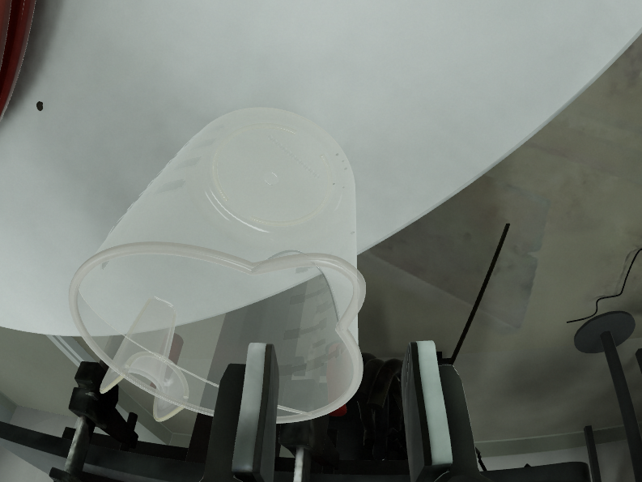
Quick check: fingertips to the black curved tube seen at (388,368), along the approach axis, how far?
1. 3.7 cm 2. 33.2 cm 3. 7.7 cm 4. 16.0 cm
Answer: 4. 16.0 cm
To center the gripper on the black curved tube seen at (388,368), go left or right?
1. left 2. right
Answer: 2. right
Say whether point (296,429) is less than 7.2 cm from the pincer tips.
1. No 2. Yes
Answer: 1. No
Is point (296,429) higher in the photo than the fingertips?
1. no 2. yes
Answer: 1. no
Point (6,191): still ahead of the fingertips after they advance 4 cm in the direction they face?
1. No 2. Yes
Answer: 2. Yes
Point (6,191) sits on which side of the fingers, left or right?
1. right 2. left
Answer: 2. left
